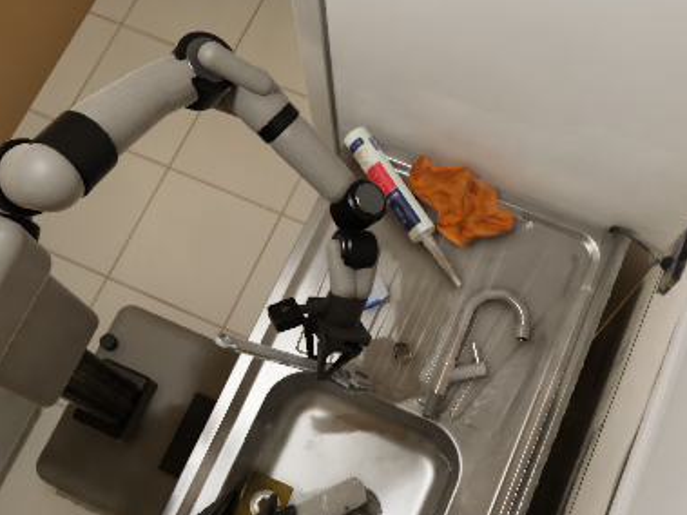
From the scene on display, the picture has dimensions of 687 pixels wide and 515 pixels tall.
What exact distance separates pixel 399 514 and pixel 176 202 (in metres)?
1.31

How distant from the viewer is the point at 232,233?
249.5 cm

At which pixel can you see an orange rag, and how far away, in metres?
(450, 185), 1.547 metres

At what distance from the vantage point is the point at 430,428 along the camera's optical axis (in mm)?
1486

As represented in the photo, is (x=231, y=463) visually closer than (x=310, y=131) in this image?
No

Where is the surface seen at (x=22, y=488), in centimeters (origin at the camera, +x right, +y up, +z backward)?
(-82.3, -59.3, -229.6)

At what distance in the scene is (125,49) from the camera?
2.71m

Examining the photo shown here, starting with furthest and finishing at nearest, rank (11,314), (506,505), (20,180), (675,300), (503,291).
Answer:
(503,291) > (506,505) > (675,300) > (11,314) > (20,180)

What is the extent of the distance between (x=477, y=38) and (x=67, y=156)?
0.55 m

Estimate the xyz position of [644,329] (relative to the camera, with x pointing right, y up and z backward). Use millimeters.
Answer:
(461, -110, -1371)

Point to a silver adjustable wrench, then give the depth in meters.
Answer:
(285, 358), 1.284 meters

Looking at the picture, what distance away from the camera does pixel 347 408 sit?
5.130ft

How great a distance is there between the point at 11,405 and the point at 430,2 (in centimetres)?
152.0

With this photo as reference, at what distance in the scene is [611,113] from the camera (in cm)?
122.5

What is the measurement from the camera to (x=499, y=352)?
1.49 m

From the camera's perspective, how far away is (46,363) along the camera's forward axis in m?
1.31

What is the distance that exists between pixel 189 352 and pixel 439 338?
2.875 ft

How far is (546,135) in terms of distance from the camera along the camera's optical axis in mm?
1355

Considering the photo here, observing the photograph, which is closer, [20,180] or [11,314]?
[20,180]
